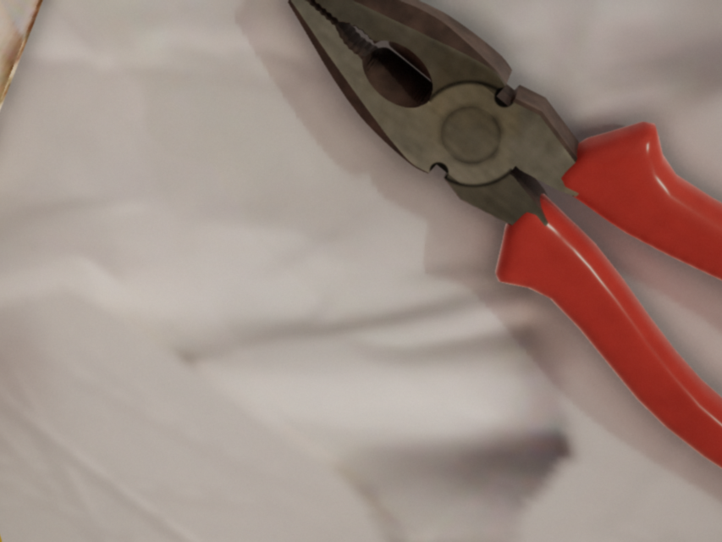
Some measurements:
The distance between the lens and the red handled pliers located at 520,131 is 189 millimetres.
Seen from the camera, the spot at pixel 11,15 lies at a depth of 210 millimetres.
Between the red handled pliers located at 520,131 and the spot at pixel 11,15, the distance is 131 millimetres.
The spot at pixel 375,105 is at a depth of 196 millimetres.
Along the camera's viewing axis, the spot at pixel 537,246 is 200 millimetres out.
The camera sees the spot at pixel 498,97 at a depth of 187 millimetres.
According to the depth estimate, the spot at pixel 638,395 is 214 millimetres from the camera.
